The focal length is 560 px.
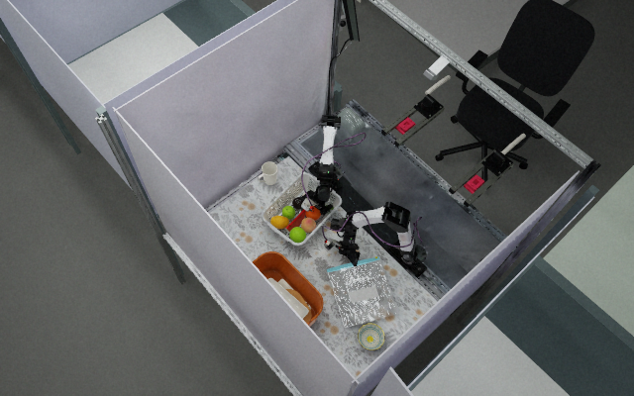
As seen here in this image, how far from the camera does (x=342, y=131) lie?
10.204ft

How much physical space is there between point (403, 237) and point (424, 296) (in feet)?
1.149

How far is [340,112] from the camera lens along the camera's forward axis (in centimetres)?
317.4

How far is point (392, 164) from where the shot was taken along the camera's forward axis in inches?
118.68

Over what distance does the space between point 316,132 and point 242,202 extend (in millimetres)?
592

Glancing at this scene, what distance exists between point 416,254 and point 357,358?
567 millimetres

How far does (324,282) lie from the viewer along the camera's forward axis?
105.23 inches

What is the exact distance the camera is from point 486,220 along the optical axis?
9.447 feet

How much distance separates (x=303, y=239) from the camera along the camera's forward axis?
2.713 metres

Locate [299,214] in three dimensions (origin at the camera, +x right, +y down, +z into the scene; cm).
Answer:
(-8.6, 8.1, 277.1)

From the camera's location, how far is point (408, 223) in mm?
2459

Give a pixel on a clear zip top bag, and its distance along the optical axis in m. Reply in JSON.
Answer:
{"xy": [367, 301], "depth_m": 2.614}

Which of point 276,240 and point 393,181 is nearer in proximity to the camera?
point 276,240

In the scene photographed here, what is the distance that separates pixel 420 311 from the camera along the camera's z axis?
8.600 ft

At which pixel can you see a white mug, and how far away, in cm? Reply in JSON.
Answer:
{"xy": [267, 171], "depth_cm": 291.9}

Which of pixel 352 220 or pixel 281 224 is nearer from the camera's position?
pixel 352 220

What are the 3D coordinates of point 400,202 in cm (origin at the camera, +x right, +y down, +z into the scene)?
(43.5, 2.3, 290.4)

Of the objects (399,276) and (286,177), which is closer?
(399,276)

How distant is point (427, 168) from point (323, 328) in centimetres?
105.1
